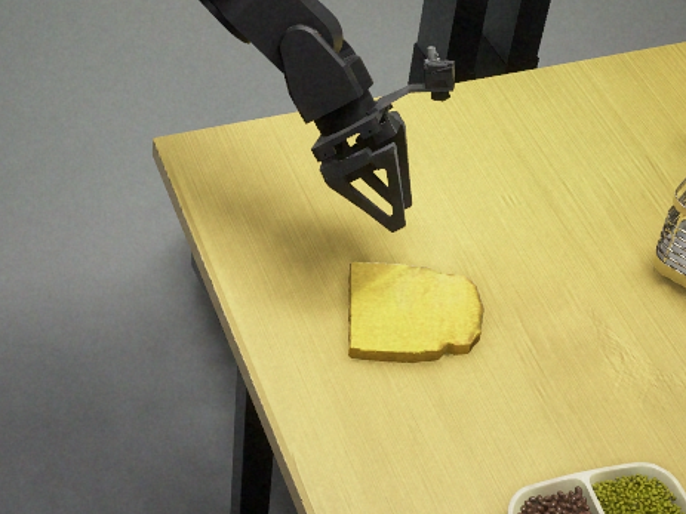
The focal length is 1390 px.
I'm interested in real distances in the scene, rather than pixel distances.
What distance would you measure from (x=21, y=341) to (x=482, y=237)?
3.375ft

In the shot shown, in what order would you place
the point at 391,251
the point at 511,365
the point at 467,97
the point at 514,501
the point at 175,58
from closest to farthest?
the point at 514,501, the point at 511,365, the point at 391,251, the point at 467,97, the point at 175,58

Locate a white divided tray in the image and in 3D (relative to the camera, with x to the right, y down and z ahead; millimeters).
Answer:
(514, 502), at (143, 204, 1151)

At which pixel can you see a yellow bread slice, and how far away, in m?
(457,313), 1.293 m

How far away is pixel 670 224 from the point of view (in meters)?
1.358

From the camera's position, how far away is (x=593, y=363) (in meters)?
1.286

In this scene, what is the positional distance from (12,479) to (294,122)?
82.0 cm

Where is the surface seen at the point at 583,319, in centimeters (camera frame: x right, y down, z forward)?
(22.9, 5.9, 132.2)

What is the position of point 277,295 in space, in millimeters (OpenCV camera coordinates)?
(-62, 36, 1310)

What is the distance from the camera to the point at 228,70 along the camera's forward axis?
2656 mm

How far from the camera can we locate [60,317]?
221.1 cm

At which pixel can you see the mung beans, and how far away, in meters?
(648,510), 1.160 meters

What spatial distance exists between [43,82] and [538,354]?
1.553 metres

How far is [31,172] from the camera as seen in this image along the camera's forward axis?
2.425m

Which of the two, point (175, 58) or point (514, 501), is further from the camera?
point (175, 58)

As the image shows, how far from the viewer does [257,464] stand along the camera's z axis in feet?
5.532

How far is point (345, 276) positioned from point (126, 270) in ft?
3.356

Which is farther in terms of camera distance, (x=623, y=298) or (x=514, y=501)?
(x=623, y=298)

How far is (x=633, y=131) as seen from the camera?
59.57 inches

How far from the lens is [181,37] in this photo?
271.0 cm
